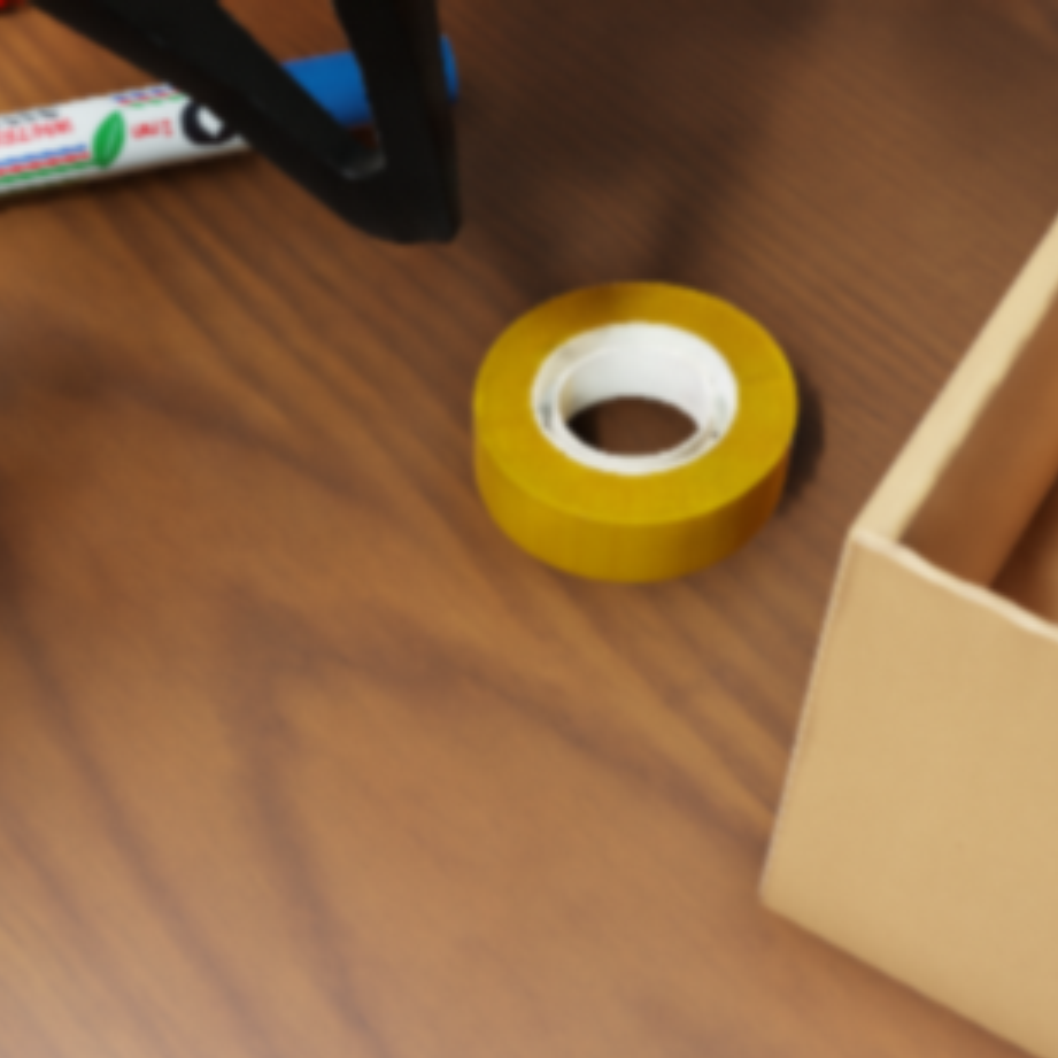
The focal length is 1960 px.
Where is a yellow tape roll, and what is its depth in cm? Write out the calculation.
Pixel: (597, 356)
Endpoints: (475, 432), (791, 432)
Apparent size = 791 - 475 = 316 px
Actual size ≈ 5.4 cm
Depth = focal length × actual size / apparent size = 1960 × 5.4 / 316 = 33.5 cm
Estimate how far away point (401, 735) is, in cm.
32.9
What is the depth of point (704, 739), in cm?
32.6
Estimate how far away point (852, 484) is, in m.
0.35
